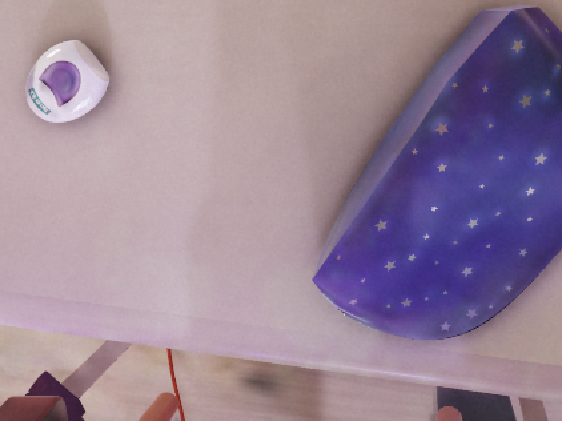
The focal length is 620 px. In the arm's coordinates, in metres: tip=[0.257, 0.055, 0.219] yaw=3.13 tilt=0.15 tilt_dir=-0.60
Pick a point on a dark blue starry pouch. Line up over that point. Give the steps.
Dark blue starry pouch: at (436, 195)
Going straight down, the gripper lands at: (394, 193)
Gap right in the picture ≈ 0.022 m
Gap up in the picture ≈ -0.002 m
Picture right, in the arm's axes = (cos(yaw), sin(yaw)) = (cos(3.13), sin(3.13)) = (-1.000, 0.012)
Picture up, in the arm's axes = (-sin(yaw), cos(yaw)) = (-0.012, -1.000)
Move = gap right × picture right + gap up × picture up = 0.022 × (-1.000, 0.012) + (-0.002) × (-0.012, -1.000) = (-0.022, 0.002) m
Goal = tip + move = (0.257, 0.055) + (-0.022, 0.002) = (0.235, 0.057) m
Distance to move = √((-0.022)² + 0.002²) = 0.022 m
Lined up already (within 0.02 m)? 0.022 ≥ 0.02, so no
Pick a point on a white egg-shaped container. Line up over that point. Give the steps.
White egg-shaped container: at (56, 81)
Going straight down, the gripper lands at: (394, 193)
Gap right in the picture ≈ -0.202 m
Gap up in the picture ≈ 0.056 m
Picture right, in the arm's axes = (cos(yaw), sin(yaw)) = (cos(3.13), sin(3.13)) = (-1.000, 0.012)
Picture up, in the arm's axes = (-sin(yaw), cos(yaw)) = (-0.012, -1.000)
Move = gap right × picture right + gap up × picture up = -0.202 × (-1.000, 0.012) + 0.056 × (-0.012, -1.000) = (0.201, -0.058) m
Goal = tip + move = (0.257, 0.055) + (0.201, -0.058) = (0.458, -0.003) m
Distance to move = √(0.201² + (-0.058)²) = 0.209 m
Lined up already (within 0.02 m)? 0.209 ≥ 0.02, so no
